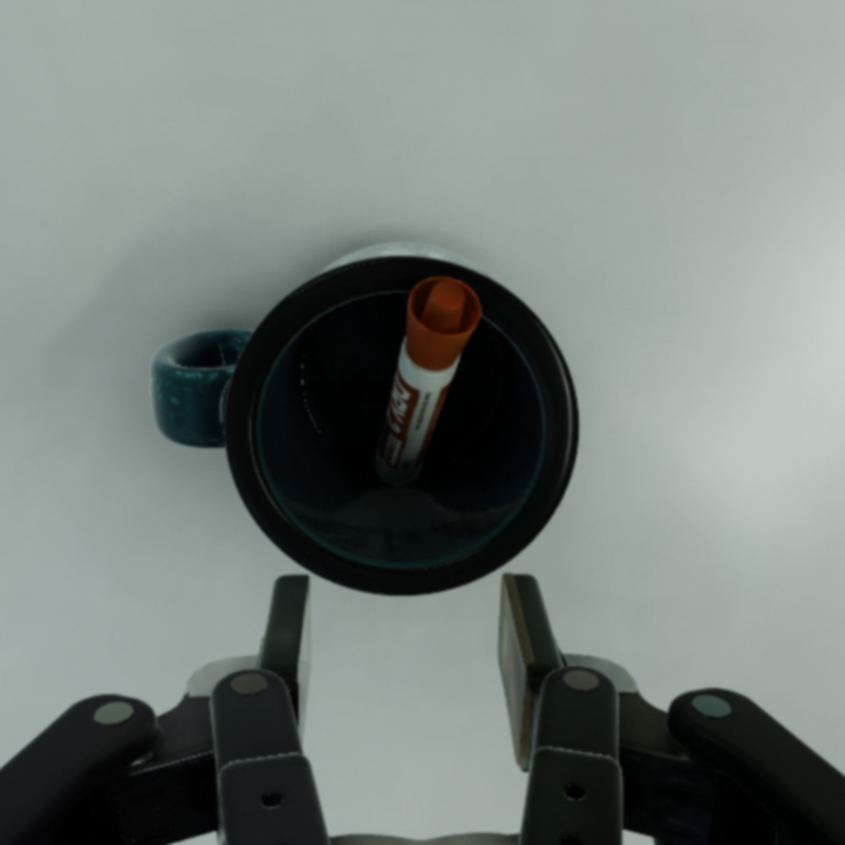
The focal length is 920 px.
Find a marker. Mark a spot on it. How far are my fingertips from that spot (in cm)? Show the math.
Where the fingertips would meet: at (406, 615), depth ~ 19.1 cm
Marker: at (411, 430), depth ~ 29.6 cm
Forward = object depth - fingertip depth = 29.6 - 19.1 = 10.5 cm
Right of the fingertips ~ 0.4 cm
Down from the fingertips ~ -4.0 cm
Distance = sqrt(forward**2 + right**2 + down**2) = sqrt(10.5**2 + 0.4**2 + (-4.0)**2) = 11.2 cm
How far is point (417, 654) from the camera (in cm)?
39.4
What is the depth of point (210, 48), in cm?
32.1
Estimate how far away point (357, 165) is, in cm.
33.2
